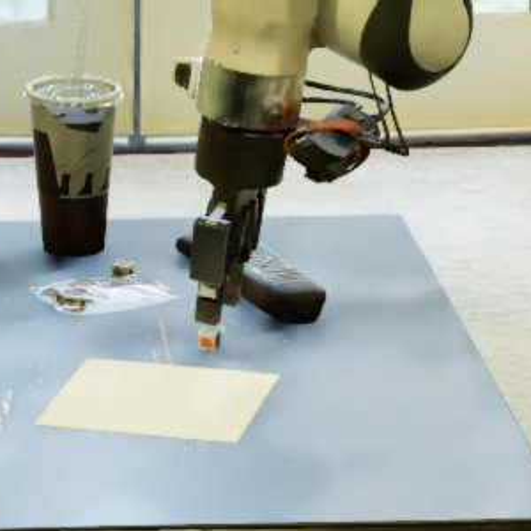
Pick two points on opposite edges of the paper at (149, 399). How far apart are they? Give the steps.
Real size: about 16.5 cm
Opposite edges: (60, 391), (258, 409)
Apparent size = sqrt((258 - 60)^2 + (409 - 391)^2) = 199 px
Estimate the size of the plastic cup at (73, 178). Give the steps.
Real size: about 14.4 cm
Opposite edges: (73, 109), (73, 256)
Apparent size = 256 - 109 = 147 px
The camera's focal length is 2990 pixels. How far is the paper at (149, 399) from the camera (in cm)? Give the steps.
Distance from the camera = focal length * real size / apparent size = 2990 * 16.5 / 199 = 247.9 cm
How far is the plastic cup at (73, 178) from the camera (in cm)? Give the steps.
Distance from the camera = focal length * real size / apparent size = 2990 * 14.4 / 147 = 292.9 cm
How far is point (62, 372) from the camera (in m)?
2.511
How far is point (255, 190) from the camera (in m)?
2.541
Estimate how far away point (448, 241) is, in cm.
420.8
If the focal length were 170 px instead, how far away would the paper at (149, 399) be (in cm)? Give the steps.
Distance from the camera = focal length * real size / apparent size = 170 * 16.5 / 199 = 14.1 cm
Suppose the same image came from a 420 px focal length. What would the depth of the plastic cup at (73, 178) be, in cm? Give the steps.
Distance from the camera = focal length * real size / apparent size = 420 * 14.4 / 147 = 41.1 cm
